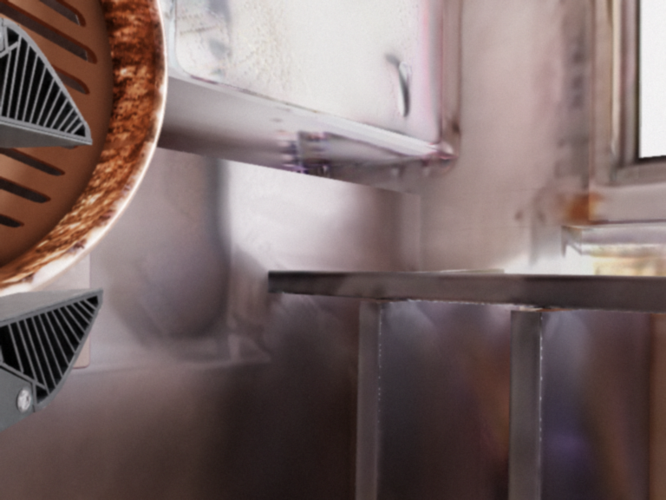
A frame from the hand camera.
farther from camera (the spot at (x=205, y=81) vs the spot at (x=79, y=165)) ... The spot at (x=205, y=81)
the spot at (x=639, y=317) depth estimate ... 65 cm
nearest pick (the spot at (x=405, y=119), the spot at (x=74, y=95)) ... The spot at (x=74, y=95)
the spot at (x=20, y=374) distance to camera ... 14 cm
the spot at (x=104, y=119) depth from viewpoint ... 28 cm
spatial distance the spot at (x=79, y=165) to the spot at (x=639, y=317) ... 58 cm
